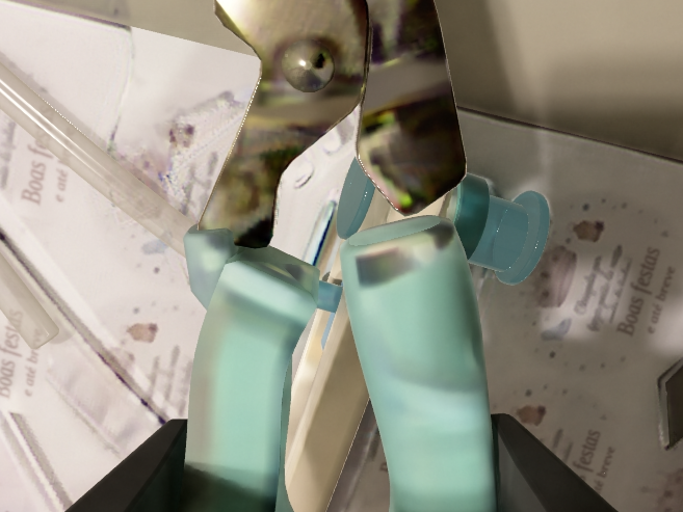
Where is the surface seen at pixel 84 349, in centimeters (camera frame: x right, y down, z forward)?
(-6.1, 2.2, 19.1)

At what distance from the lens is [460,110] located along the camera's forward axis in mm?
179

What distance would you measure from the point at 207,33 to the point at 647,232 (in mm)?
111

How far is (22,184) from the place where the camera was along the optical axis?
0.596 feet

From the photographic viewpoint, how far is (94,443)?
0.196 m

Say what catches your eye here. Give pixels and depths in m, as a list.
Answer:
- clear glue stick (79, 158): 0.170 m

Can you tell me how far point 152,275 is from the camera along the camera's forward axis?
0.187 meters

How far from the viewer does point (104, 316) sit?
7.44 inches

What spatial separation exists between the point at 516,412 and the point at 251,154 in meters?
0.126

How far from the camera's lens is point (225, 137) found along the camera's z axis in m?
0.180

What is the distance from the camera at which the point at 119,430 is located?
0.641 feet

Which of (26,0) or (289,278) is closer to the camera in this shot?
(289,278)

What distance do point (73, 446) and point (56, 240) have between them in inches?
2.00

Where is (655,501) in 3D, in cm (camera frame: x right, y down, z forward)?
(8.1, 6.3, 20.5)

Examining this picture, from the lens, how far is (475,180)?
166 millimetres

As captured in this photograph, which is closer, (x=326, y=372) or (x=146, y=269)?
(x=326, y=372)

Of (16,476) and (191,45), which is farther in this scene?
(16,476)

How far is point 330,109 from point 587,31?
10.6 cm
